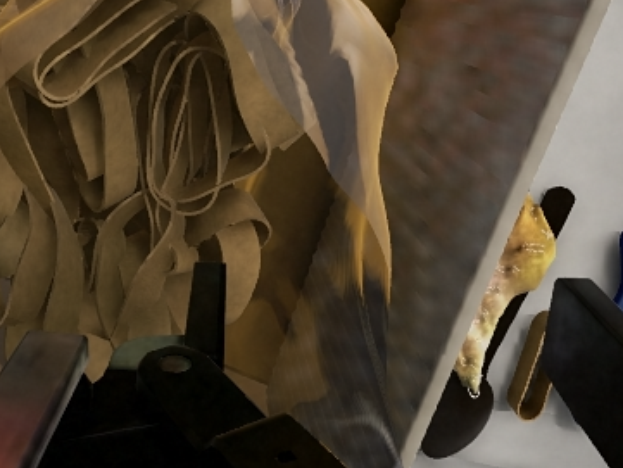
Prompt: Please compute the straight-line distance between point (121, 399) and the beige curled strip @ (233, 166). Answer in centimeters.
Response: Approx. 11.3 cm.

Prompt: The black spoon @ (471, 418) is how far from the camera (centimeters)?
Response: Approx. 39.9 cm.

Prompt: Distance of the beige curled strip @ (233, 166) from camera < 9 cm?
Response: No.

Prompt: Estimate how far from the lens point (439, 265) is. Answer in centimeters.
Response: Approx. 23.8 cm.

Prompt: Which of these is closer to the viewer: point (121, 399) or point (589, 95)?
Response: Point (121, 399).

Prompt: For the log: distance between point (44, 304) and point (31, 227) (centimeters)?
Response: Approx. 2.2 cm.

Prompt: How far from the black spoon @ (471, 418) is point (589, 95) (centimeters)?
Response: Approx. 16.5 cm.

